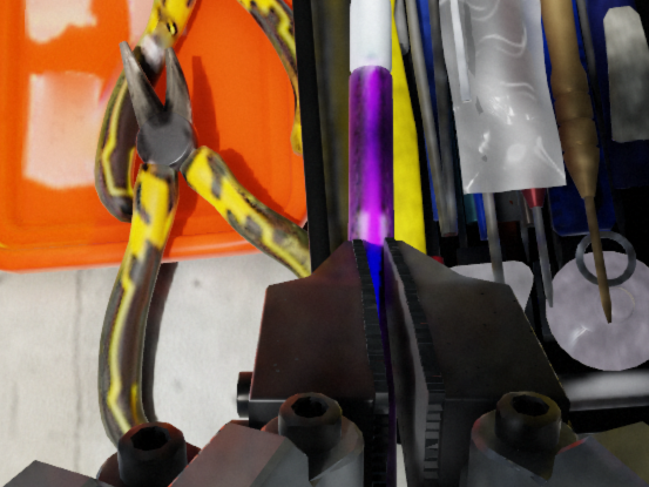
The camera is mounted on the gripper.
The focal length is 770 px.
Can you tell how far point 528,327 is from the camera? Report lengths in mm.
87
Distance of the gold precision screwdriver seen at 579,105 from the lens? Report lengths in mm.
215
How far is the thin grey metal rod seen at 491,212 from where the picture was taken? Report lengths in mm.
214
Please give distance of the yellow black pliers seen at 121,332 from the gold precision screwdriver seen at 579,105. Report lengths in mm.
146
